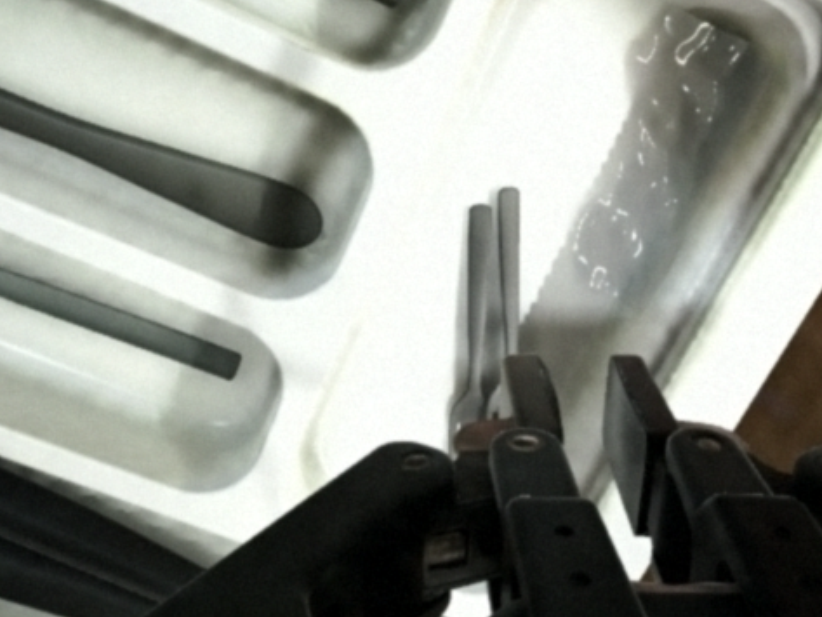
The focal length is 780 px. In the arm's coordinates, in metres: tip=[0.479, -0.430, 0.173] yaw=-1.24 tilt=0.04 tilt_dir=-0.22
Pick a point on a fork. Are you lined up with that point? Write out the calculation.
Fork: at (510, 245)
Going straight down, the gripper lands at: (517, 299)
Offset right in the image ≈ -0.003 m
Offset up in the image ≈ 0.016 m
Image right, in the arm's axes = (cos(yaw), sin(yaw)) = (cos(-1.24), sin(-1.24)) = (0.325, -0.946)
Image up, in the arm's axes = (-sin(yaw), cos(yaw)) = (0.946, 0.325)
Move = offset right × image right + offset up × image up = -0.003 × (0.325, -0.946) + 0.016 × (0.946, 0.325) = (0.014, 0.008) m
Goal = tip + move = (0.479, -0.430) + (0.014, 0.008) = (0.493, -0.422) m
Length of the move = √(0.014² + 0.008²) = 0.016 m
Lined up (within 0.02 m)? 0.016 < 0.02, so yes
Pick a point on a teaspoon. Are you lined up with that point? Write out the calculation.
Teaspoon: at (193, 355)
Going straight down, the gripper lands at: (517, 299)
Offset right in the image ≈ -0.103 m
Offset up in the image ≈ -0.021 m
Image right, in the arm's axes = (cos(yaw), sin(yaw)) = (cos(-1.24), sin(-1.24)) = (0.325, -0.946)
Image up, in the arm's axes = (-sin(yaw), cos(yaw)) = (0.946, 0.325)
Move = offset right × image right + offset up × image up = -0.103 × (0.325, -0.946) + (-0.021) × (0.946, 0.325) = (-0.053, 0.091) m
Goal = tip + move = (0.479, -0.430) + (-0.053, 0.091) = (0.426, -0.339) m
Length of the move = √((-0.053)² + 0.091²) = 0.105 m
Lined up (within 0.02 m)? 0.105 ≥ 0.02, so no
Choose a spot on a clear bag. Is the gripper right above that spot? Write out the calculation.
Clear bag: at (692, 59)
Going straight down, the gripper lands at: (517, 299)
Offset right in the image ≈ 0.048 m
Offset up in the image ≈ 0.071 m
Image right, in the arm's axes = (cos(yaw), sin(yaw)) = (cos(-1.24), sin(-1.24)) = (0.325, -0.946)
Image up, in the arm's axes = (-sin(yaw), cos(yaw)) = (0.946, 0.325)
Move = offset right × image right + offset up × image up = 0.048 × (0.325, -0.946) + 0.071 × (0.946, 0.325) = (0.083, -0.022) m
Goal = tip + move = (0.479, -0.430) + (0.083, -0.022) = (0.562, -0.452) m
Length of the move = √(0.083² + (-0.022)²) = 0.086 m
Lined up (within 0.02 m)? 0.086 ≥ 0.02, so no
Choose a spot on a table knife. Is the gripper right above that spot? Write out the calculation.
Table knife: at (233, 192)
Going straight down, the gripper lands at: (517, 299)
Offset right in the image ≈ -0.086 m
Offset up in the image ≈ 0.032 m
Image right, in the arm's axes = (cos(yaw), sin(yaw)) = (cos(-1.24), sin(-1.24)) = (0.325, -0.946)
Image up, in the arm's axes = (-sin(yaw), cos(yaw)) = (0.946, 0.325)
Move = offset right × image right + offset up × image up = -0.086 × (0.325, -0.946) + 0.032 × (0.946, 0.325) = (0.002, 0.092) m
Goal = tip + move = (0.479, -0.430) + (0.002, 0.092) = (0.481, -0.338) m
Length of the move = √(0.002² + 0.092²) = 0.092 m
Lined up (within 0.02 m)? 0.092 ≥ 0.02, so no
